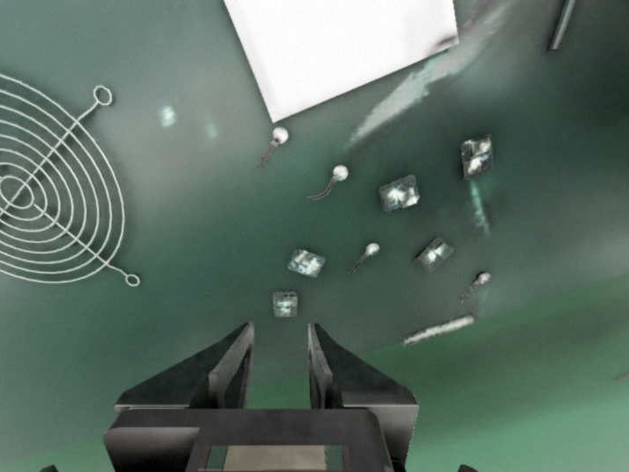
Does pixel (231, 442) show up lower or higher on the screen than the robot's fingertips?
Lower.
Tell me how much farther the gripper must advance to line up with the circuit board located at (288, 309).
About 3.2 centimetres.
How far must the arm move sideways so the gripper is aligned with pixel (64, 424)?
Left 19.4 centimetres.
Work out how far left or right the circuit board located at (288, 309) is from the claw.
Right 0.3 centimetres.
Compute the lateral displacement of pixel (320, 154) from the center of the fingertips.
Right 2.1 centimetres.
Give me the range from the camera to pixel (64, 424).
About 24.2 centimetres.
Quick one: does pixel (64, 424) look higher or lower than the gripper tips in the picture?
Lower.
